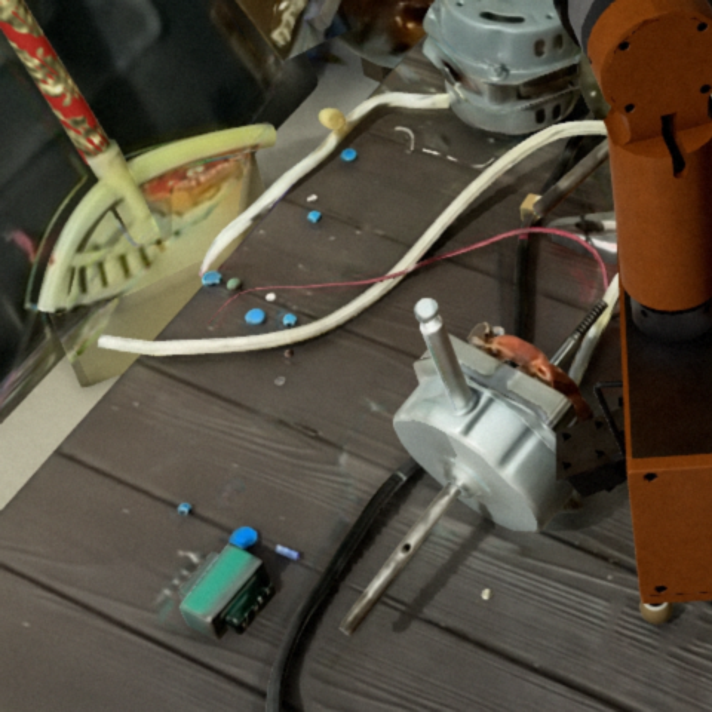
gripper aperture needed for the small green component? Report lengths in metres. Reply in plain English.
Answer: To fit around the small green component, the fingers should spread 0.045 metres.
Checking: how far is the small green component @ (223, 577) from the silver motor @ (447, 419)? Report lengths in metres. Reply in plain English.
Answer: In the real scene, the small green component @ (223, 577) and the silver motor @ (447, 419) are separated by 0.139 metres, point to point.
